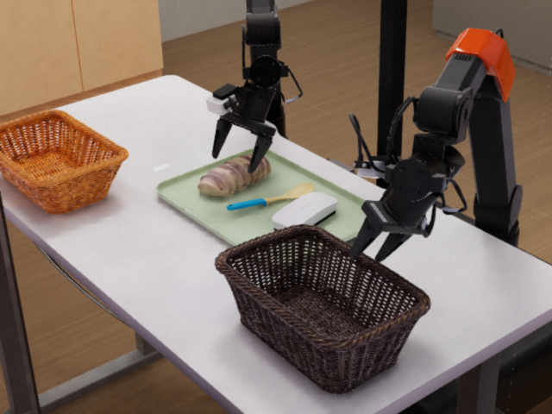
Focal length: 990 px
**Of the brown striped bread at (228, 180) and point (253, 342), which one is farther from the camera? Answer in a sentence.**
The farther one is the brown striped bread at (228, 180).

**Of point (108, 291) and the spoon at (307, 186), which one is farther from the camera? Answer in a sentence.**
The farther one is the spoon at (307, 186).

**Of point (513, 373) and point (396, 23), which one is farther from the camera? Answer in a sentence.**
The farther one is point (513, 373).

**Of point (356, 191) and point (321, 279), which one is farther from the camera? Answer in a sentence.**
The farther one is point (356, 191).

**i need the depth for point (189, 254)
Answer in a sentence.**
I'd estimate 1.67 m.

